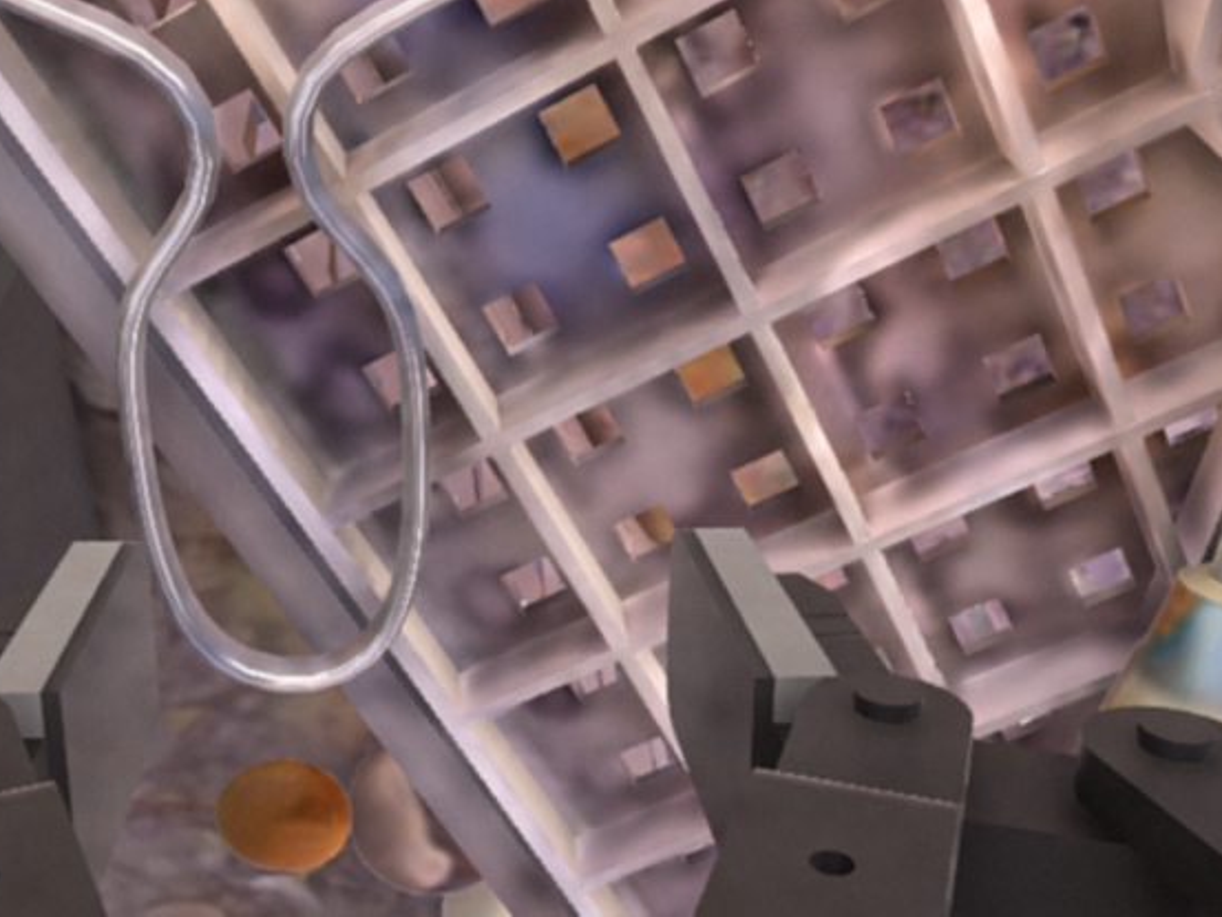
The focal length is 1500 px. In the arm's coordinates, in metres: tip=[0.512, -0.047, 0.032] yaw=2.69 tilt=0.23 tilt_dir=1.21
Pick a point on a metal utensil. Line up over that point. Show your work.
Metal utensil: pixel (140, 465)
Going straight down, the gripper lands at: (400, 390)
Error right in the image ≈ -0.035 m
Error up in the image ≈ -0.009 m
Image right, in the arm's axes = (cos(yaw), sin(yaw)) = (cos(2.69), sin(2.69)) = (-0.900, 0.436)
Image up, in the arm's axes = (-sin(yaw), cos(yaw)) = (-0.436, -0.900)
Move = error right × image right + error up × image up = -0.035 × (-0.900, 0.436) + (-0.009) × (-0.436, -0.900) = (0.035, -0.007) m
Target = tip + move = (0.512, -0.047) + (0.035, -0.007) = (0.547, -0.054) m
Length of the move = √(0.035² + (-0.007)²) = 0.036 m
Lined up before moving (within 0.02 m)? 0.036 ≥ 0.02, so no
